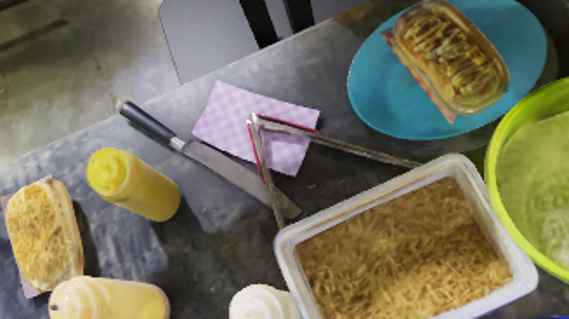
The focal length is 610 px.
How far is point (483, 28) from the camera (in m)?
0.87
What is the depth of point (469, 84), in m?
0.80
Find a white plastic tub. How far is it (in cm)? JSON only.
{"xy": [299, 286], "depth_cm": 74.0}
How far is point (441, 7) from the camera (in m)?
0.85
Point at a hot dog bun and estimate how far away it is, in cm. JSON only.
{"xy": [448, 52], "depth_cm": 82.0}
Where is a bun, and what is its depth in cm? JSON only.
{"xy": [37, 248], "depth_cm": 86.7}
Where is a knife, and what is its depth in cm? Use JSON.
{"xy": [143, 117], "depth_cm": 93.5}
